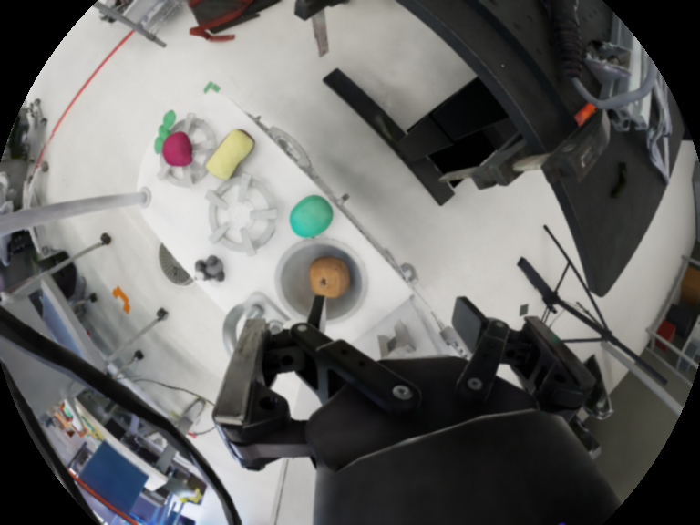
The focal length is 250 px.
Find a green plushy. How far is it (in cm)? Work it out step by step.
Pixel: (304, 221)
Opposite edges: (290, 226), (331, 206)
Apparent size = √((331 - 290)² + (226 - 206)²) = 46 px
Physical size ≈ 6.7 cm
Depth = focal length × physical size / apparent size = 250 × 6.7 / 46 = 36.4 cm
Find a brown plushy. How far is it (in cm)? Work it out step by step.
Pixel: (324, 282)
Opposite edges: (329, 256), (329, 298)
Apparent size = 298 - 256 = 42 px
Physical size ≈ 7.5 cm
Depth = focal length × physical size / apparent size = 250 × 7.5 / 42 = 44.6 cm
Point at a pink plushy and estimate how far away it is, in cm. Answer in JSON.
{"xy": [180, 145], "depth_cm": 30.7}
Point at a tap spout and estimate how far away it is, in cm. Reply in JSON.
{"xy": [230, 342], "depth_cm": 28.9}
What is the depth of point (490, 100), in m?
0.229
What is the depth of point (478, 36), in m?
0.112
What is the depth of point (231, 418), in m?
0.055
